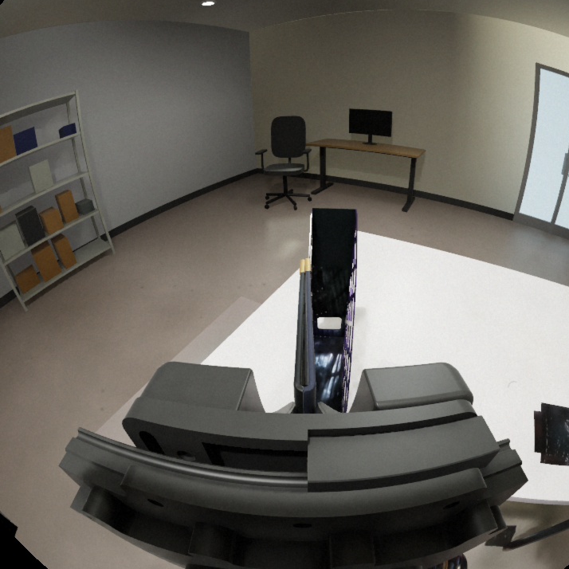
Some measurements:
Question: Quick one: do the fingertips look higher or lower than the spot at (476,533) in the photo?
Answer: The fingertips are higher in the photo.

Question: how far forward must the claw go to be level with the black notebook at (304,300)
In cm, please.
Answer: Roughly 7.5 cm ahead of the tips.

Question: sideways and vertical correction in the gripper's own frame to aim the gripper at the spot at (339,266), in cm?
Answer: To line the gripper up with the spot at (339,266) in its own frame, it should move 6.0 cm to the right and 5.1 cm down.

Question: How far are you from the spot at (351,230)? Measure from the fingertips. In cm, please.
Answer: 35.0 cm away.

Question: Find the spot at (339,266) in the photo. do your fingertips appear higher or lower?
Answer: In the photo, the fingertips appear lower than the spot at (339,266).

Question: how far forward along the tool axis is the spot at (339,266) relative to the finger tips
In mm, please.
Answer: About 358 mm, forward only.

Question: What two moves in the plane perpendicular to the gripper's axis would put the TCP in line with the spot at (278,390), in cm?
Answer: It's 5.3 cm to the left and 26.7 cm down in the gripper's frame.

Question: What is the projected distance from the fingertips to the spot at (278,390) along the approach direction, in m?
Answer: 0.262 m in the pointing direction.

